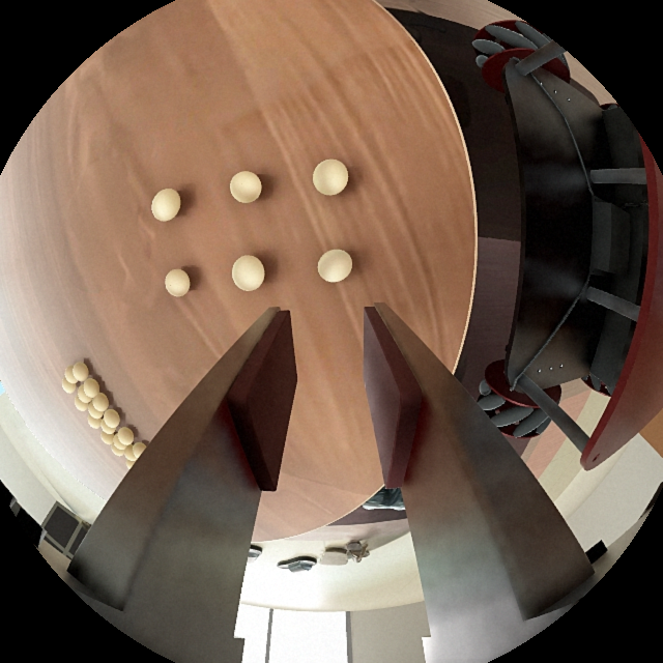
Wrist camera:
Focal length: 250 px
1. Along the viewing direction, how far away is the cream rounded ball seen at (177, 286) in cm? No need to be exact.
9
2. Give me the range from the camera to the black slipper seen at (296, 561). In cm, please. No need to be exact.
86
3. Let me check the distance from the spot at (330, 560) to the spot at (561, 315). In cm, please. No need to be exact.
129
